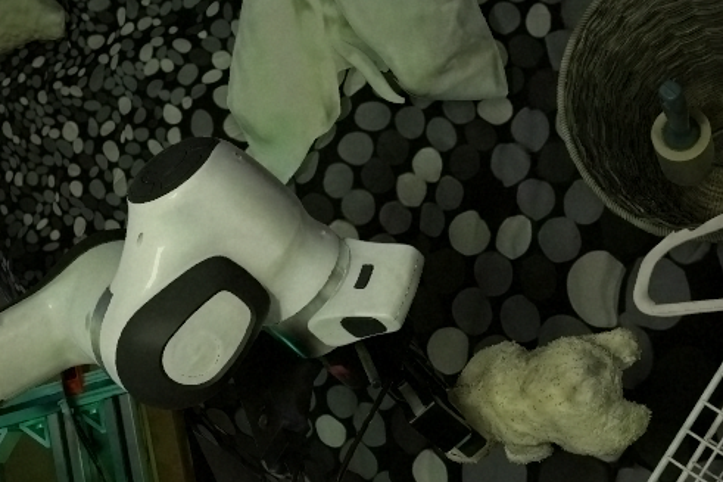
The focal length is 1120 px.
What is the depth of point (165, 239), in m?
0.729
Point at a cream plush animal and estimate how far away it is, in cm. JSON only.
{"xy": [536, 382], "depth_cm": 89.4}
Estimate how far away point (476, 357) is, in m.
0.965
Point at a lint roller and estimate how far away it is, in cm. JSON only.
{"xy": [683, 162], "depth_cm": 119.1}
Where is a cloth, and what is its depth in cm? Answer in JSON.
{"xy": [373, 19], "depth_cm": 130.9}
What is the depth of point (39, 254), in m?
1.505
